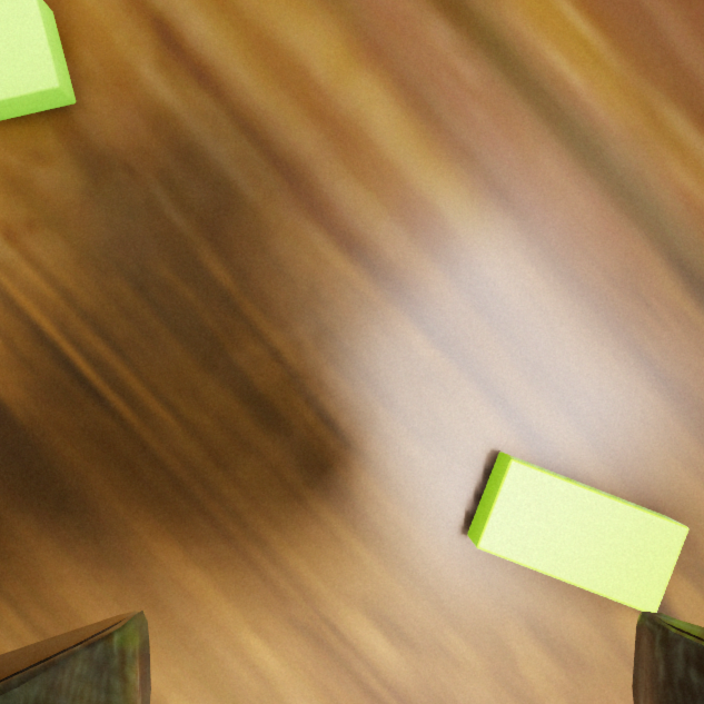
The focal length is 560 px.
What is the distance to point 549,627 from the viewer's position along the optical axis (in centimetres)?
16.9

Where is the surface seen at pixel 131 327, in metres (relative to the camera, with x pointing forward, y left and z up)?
(0.163, 0.064, 0.007)

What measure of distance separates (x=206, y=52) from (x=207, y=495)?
0.13 metres

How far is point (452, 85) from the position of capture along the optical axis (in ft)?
0.55

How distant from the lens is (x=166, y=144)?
0.16 meters

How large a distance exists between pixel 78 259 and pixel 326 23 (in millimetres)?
100

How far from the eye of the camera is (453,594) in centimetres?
16.8

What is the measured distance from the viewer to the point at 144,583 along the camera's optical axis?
0.538 ft

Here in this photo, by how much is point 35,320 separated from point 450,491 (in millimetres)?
131

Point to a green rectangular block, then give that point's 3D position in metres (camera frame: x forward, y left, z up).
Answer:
(564, 535), at (0.158, -0.060, -0.052)

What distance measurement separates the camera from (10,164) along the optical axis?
161 millimetres

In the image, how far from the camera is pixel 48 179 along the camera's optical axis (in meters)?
0.16

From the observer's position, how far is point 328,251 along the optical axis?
166 millimetres

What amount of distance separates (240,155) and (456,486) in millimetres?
117

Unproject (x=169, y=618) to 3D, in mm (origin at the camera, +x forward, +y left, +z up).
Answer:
(164, 54, -78)
